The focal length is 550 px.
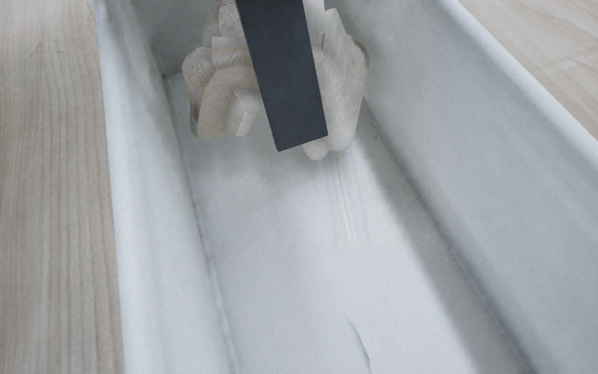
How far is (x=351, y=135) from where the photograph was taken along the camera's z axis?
215 millimetres

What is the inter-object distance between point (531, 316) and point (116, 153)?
12.8cm

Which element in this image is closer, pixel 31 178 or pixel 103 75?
pixel 103 75

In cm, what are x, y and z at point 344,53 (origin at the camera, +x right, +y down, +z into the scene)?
(1.6, -4.7, 19.6)

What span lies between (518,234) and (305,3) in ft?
0.330

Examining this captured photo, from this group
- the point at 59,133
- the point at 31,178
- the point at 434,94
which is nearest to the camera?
the point at 434,94

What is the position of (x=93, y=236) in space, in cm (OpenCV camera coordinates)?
(-9.6, 2.3, 25.6)

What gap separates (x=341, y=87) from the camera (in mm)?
204

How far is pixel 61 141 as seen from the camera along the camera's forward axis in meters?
0.306

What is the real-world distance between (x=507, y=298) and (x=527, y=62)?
0.523 ft

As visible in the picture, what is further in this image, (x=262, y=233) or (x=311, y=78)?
(x=262, y=233)

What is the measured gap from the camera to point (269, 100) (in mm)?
195

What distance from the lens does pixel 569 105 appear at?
0.868 feet

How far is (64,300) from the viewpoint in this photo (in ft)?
0.770

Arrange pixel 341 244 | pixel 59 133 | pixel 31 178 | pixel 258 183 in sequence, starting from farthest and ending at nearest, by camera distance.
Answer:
pixel 59 133, pixel 31 178, pixel 258 183, pixel 341 244

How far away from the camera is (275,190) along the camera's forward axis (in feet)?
0.771

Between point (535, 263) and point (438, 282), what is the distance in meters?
0.049

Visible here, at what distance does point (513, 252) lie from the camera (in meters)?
0.165

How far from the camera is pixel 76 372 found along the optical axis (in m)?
0.211

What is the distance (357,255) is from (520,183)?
0.245ft

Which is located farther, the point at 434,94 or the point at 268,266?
the point at 268,266

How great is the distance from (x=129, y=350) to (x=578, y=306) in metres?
0.107

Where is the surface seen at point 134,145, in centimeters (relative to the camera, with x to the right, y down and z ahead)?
(-4.5, -1.1, 15.0)
